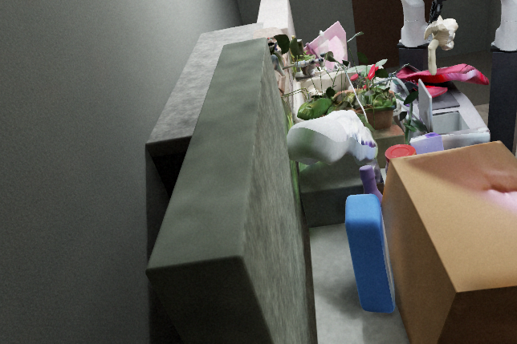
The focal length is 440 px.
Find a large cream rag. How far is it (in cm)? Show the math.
Pixel: (447, 27)
Edges: (430, 73), (443, 20)
Span in pixels = sqrt((443 - 430)^2 + (73 - 20)^2) = 55 px
True span: about 23.3 cm
Distance from the camera = focal length * true span / span in pixels = 440 * 23.3 / 55 = 186.4 cm
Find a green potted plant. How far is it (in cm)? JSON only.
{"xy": [377, 100], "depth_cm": 188.3}
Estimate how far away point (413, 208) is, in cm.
119.6
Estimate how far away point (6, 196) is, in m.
0.892
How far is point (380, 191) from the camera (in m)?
1.602
